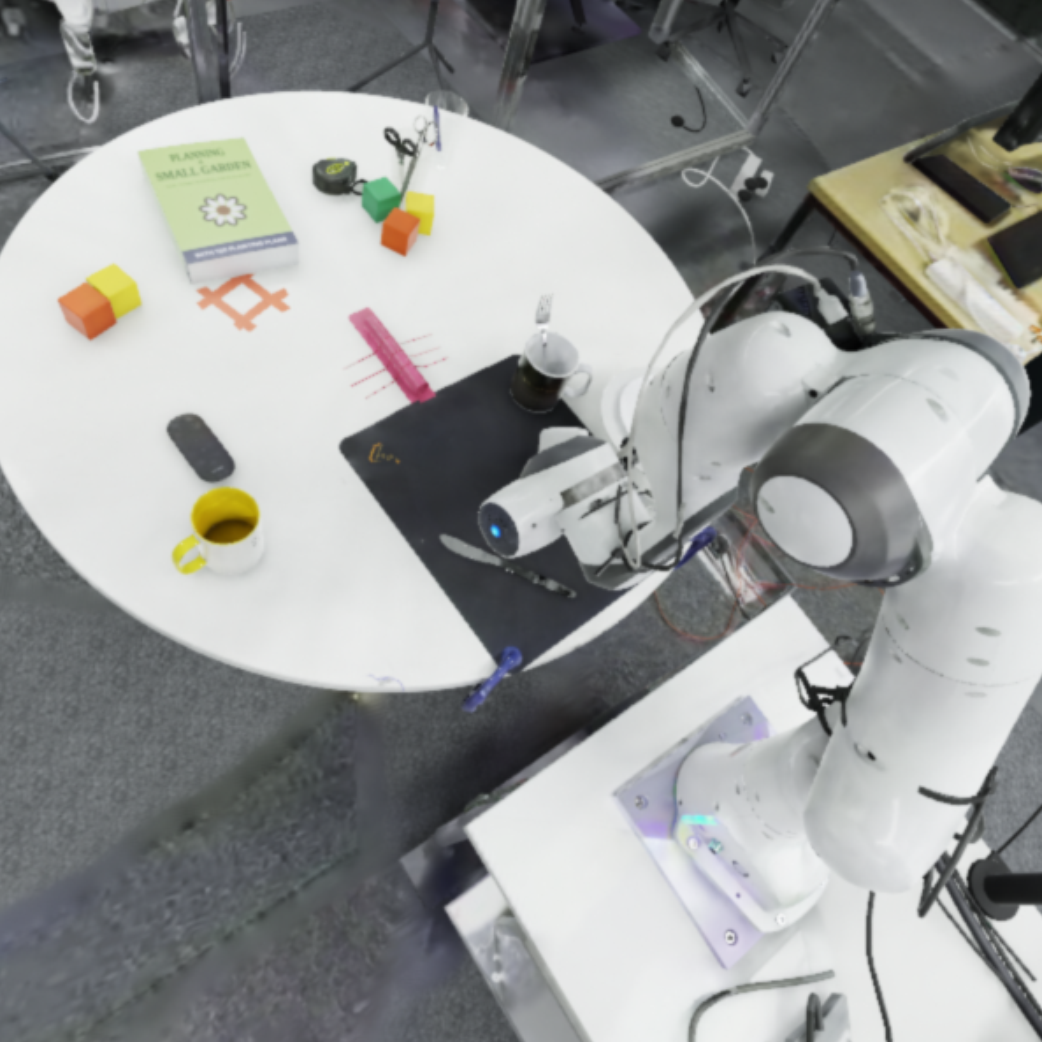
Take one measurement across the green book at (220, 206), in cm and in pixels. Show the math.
Real size ≈ 19.0 cm
Edge pixels: (167, 230), (268, 185)
Size in the image = √((268 − 167)² + (230 − 185)²) = 111 px
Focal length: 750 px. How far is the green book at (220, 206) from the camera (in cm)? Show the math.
Distance from the camera = focal length × real size ÷ size in the image = 750 × 19.0 ÷ 111 = 128.4 cm
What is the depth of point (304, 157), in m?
1.373
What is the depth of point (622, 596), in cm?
111.3
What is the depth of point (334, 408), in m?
1.145
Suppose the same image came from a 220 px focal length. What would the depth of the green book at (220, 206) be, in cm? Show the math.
Distance from the camera = focal length × real size ÷ size in the image = 220 × 19.0 ÷ 111 = 37.7 cm
